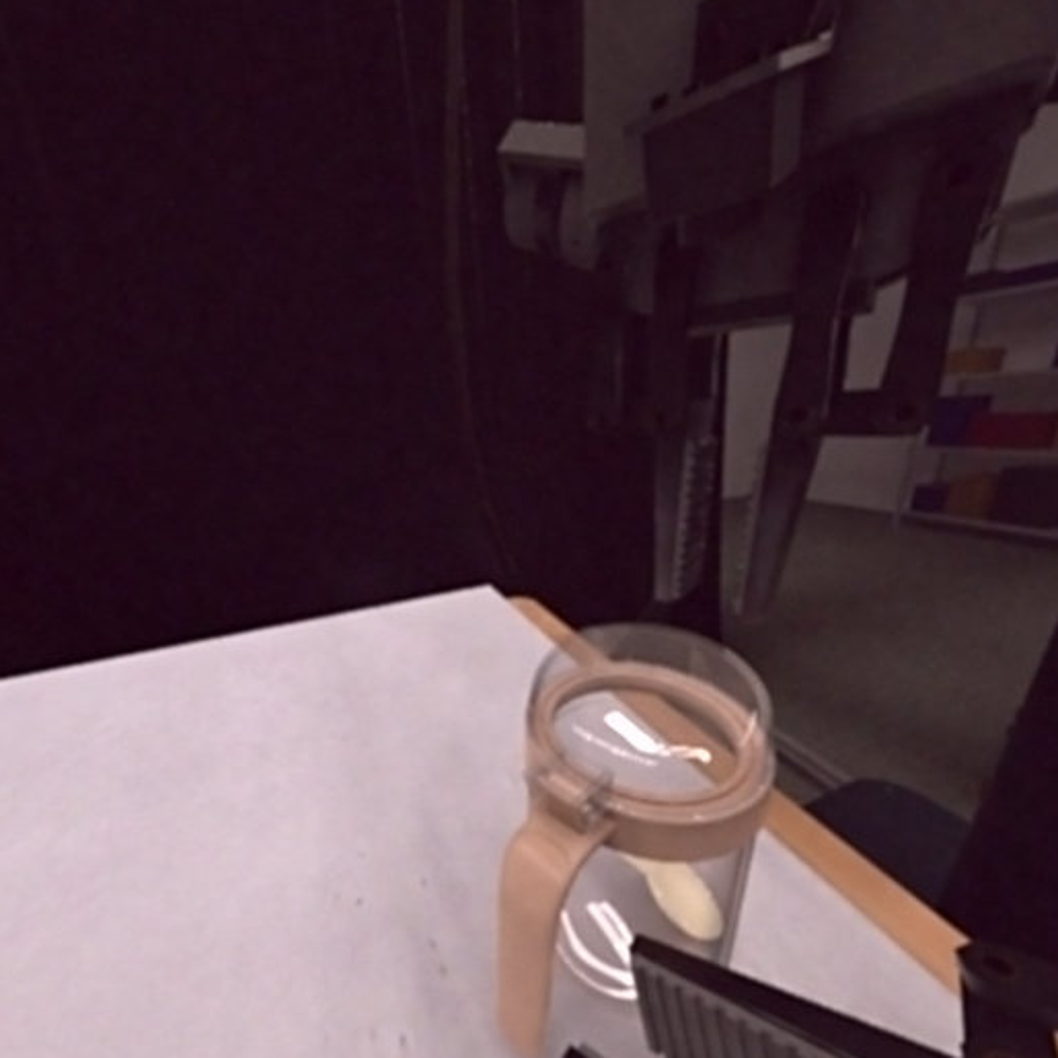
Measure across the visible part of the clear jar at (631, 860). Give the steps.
Real span ≈ 13.0 cm
Endpoints: (607, 1010), (669, 626)
Apparent span = √((669 − 607)² + (1010 − 626)²) = 389 px
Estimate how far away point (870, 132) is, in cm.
9.6
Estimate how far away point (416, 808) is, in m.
0.239
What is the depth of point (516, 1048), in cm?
12.9
